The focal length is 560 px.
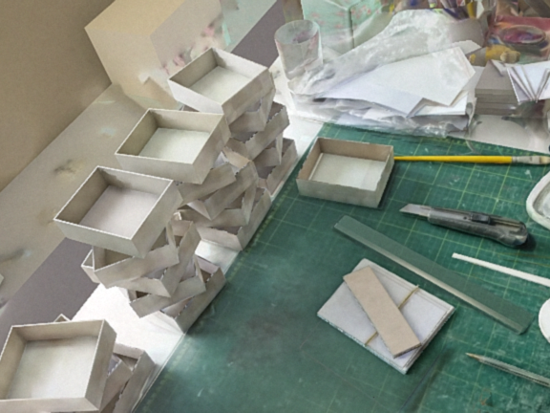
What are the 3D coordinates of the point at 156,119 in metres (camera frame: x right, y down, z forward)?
(-0.186, -0.137, 0.865)

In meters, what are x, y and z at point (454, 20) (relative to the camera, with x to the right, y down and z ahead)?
(0.319, -0.330, 0.995)

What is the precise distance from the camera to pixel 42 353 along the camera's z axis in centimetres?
73.6

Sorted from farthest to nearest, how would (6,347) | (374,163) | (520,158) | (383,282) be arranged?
(374,163)
(520,158)
(383,282)
(6,347)

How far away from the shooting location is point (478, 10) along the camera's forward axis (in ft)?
3.28

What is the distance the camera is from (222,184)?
81.4 cm

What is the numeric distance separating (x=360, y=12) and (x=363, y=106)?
0.21m

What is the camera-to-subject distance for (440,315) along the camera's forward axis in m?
0.74

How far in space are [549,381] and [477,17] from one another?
2.093ft

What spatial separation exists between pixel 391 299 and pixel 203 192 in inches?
12.03

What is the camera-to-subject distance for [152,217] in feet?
2.31

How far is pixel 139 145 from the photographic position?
844mm

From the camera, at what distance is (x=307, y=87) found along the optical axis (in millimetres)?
1047

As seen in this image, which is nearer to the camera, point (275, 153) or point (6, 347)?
point (6, 347)

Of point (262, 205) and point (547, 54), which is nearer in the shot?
point (262, 205)

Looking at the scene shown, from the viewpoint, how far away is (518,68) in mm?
934

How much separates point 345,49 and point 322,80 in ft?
0.54
